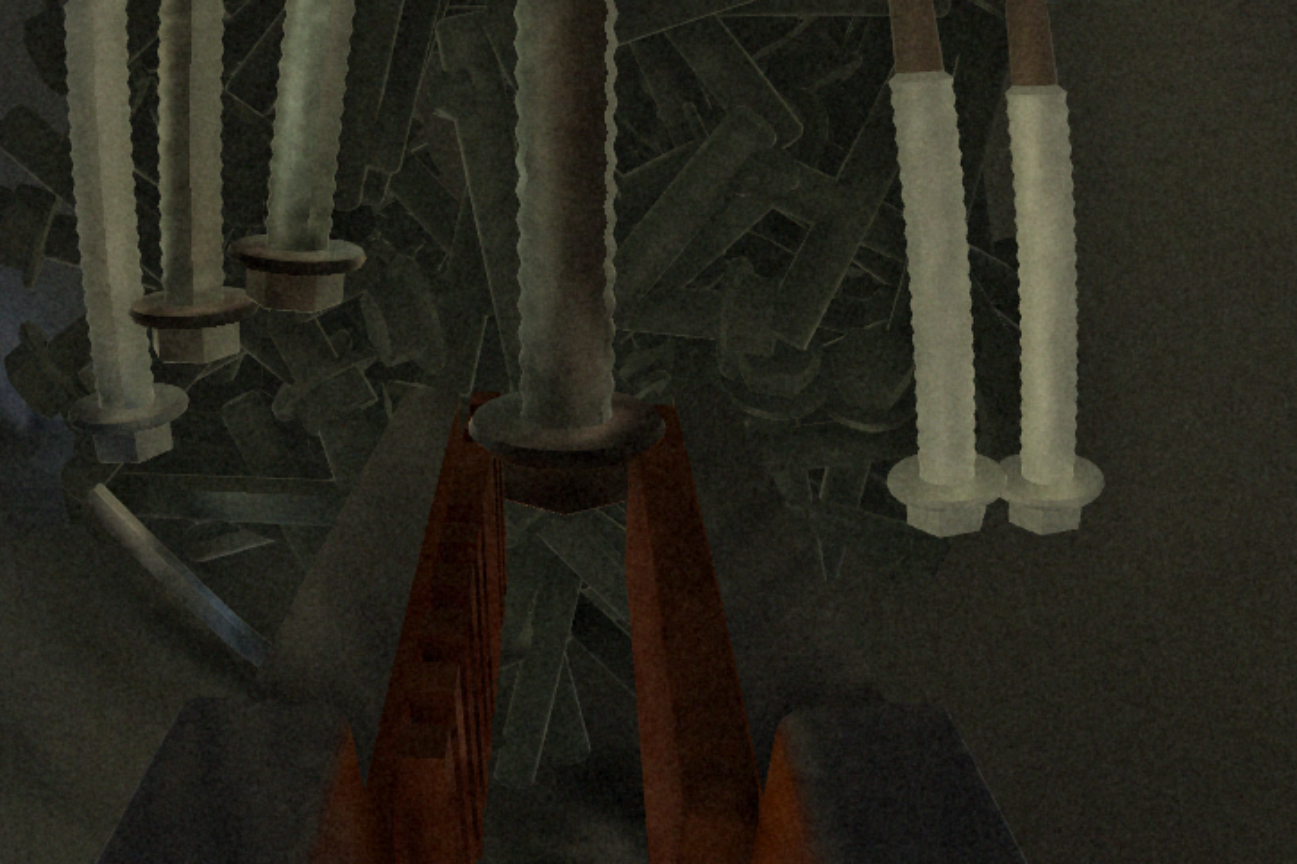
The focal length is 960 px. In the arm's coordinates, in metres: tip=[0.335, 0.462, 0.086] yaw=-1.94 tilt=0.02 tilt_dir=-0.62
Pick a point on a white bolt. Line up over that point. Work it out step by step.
White bolt: pixel (934, 213)
Going straight down, the gripper lands at: (565, 339)
Error right in the picture ≈ 0.034 m
Error up in the picture ≈ 0.018 m
Picture right, in the arm's axes = (cos(yaw), sin(yaw)) = (cos(-1.94), sin(-1.94)) = (-0.361, -0.933)
Picture up, in the arm's axes = (-sin(yaw), cos(yaw)) = (0.933, -0.361)
Move = error right × picture right + error up × picture up = 0.034 × (-0.361, -0.933) + 0.018 × (0.933, -0.361) = (0.005, -0.038) m
Goal = tip + move = (0.335, 0.462) + (0.005, -0.038) = (0.340, 0.424) m
Distance to move = √(0.005² + (-0.038)²) = 0.038 m
Lined up already (within 0.02 m)? 0.038 ≥ 0.02, so no
